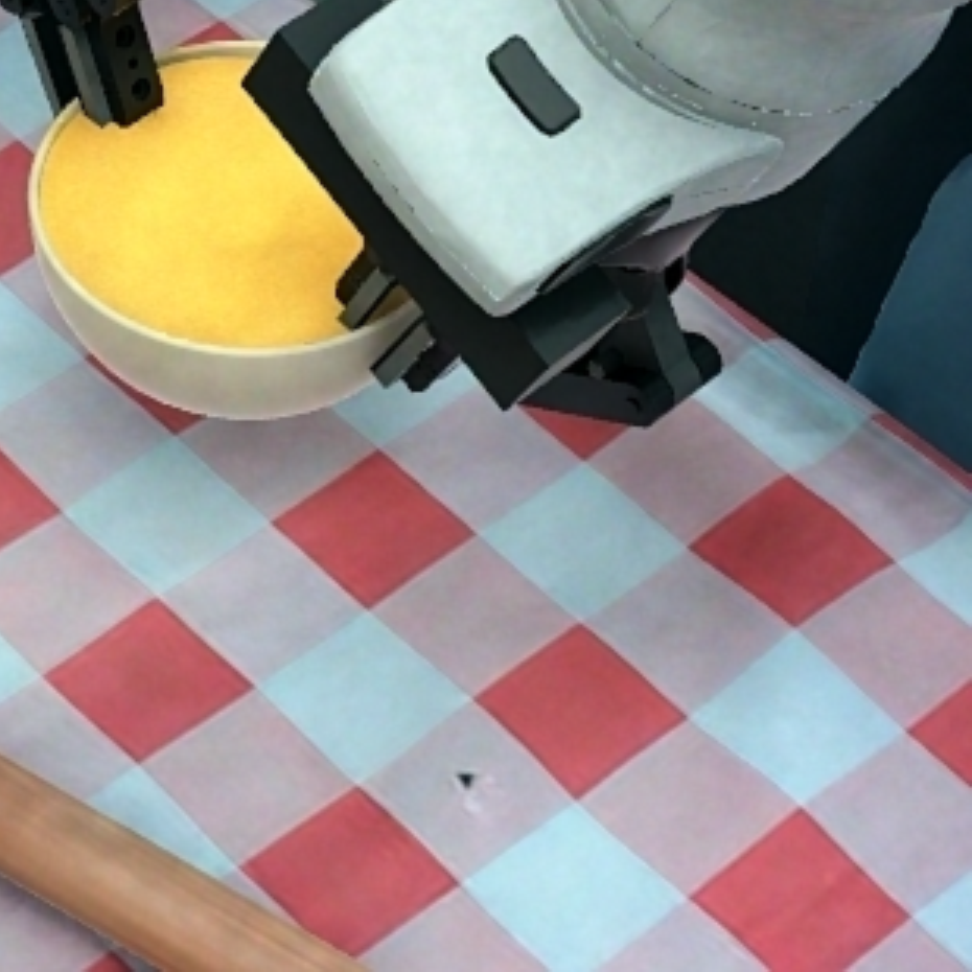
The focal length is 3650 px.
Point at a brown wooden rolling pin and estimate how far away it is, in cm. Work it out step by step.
Location: (20, 801)
Edges: (43, 899), (95, 809)
Size in pixels = √((95 − 43)² + (899 − 809)²) = 104 px
Physical size ≈ 2.6 cm
Depth = focal length × physical size ÷ size in pixels = 3650 × 2.6 ÷ 104 = 91.2 cm
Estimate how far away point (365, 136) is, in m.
0.734
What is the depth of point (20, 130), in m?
1.098
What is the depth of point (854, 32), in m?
0.706
